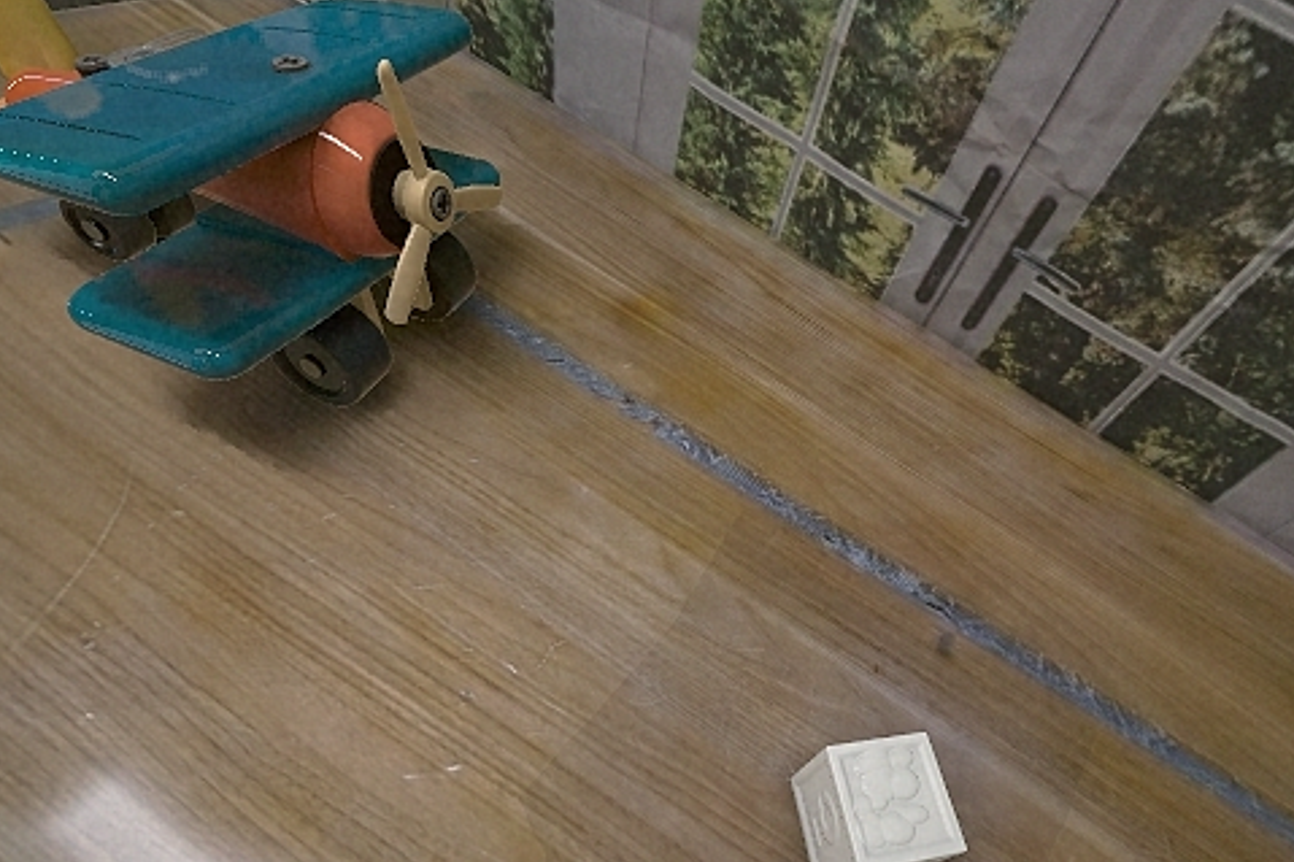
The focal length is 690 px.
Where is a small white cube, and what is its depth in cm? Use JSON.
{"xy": [841, 809], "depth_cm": 30.0}
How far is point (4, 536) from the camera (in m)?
0.32
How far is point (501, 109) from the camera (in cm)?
64.2
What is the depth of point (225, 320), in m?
0.32
